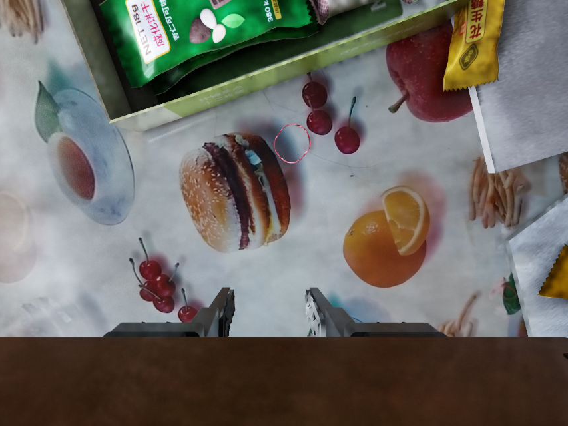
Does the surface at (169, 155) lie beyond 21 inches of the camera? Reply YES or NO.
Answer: NO.
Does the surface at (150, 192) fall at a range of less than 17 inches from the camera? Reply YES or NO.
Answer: YES.
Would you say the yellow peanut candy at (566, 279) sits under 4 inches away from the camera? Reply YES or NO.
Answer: NO.
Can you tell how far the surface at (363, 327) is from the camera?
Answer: ~3.4 inches.
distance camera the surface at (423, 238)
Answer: ~9.2 inches.
